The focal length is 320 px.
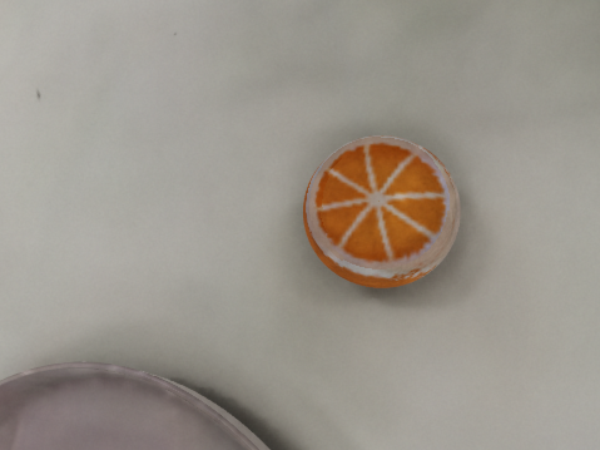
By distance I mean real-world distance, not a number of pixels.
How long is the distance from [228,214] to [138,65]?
0.426 feet

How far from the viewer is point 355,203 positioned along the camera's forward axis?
104mm

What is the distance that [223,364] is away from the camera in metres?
0.146

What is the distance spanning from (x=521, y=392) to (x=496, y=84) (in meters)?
0.124

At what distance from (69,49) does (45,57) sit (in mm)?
23

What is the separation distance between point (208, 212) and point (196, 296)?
42 mm

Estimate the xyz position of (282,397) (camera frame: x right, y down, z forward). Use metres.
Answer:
(-0.007, 0.071, 0.136)

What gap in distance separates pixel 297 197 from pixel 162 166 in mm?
85

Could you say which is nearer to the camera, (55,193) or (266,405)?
(266,405)

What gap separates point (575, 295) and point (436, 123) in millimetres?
85

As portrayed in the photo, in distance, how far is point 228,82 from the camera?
18.4cm

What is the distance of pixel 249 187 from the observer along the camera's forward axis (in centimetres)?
16.4

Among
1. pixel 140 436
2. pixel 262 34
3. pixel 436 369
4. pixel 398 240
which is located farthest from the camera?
pixel 262 34

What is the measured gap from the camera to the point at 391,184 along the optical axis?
0.102 m

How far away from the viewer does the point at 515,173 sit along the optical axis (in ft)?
0.423

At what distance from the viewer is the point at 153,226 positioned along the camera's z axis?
0.175 metres

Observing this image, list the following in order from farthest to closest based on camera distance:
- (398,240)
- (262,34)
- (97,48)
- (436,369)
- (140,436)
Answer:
(97,48), (262,34), (140,436), (436,369), (398,240)

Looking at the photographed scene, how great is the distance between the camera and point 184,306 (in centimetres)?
15.8

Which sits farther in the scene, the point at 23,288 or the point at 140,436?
the point at 23,288

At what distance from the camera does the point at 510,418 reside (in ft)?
0.368

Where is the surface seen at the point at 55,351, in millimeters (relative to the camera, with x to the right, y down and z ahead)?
(-128, 66, 174)

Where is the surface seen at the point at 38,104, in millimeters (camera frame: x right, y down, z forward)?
(-186, -86, 230)

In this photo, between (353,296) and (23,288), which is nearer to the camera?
(353,296)
